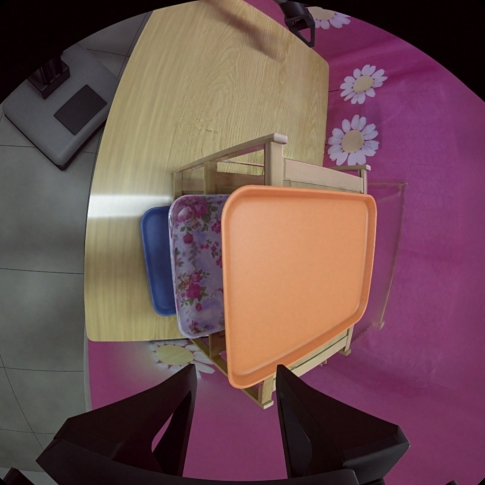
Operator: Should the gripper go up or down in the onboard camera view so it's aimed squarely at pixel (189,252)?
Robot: up
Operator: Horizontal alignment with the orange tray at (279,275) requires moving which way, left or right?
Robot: right
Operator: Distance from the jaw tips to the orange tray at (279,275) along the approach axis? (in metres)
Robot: 0.150
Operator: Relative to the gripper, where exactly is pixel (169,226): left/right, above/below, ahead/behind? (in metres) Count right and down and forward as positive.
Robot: (-0.094, -0.058, +0.206)
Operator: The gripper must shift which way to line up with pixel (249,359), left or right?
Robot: right
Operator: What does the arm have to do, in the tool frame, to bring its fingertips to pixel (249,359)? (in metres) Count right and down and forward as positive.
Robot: (+0.011, +0.090, +0.129)
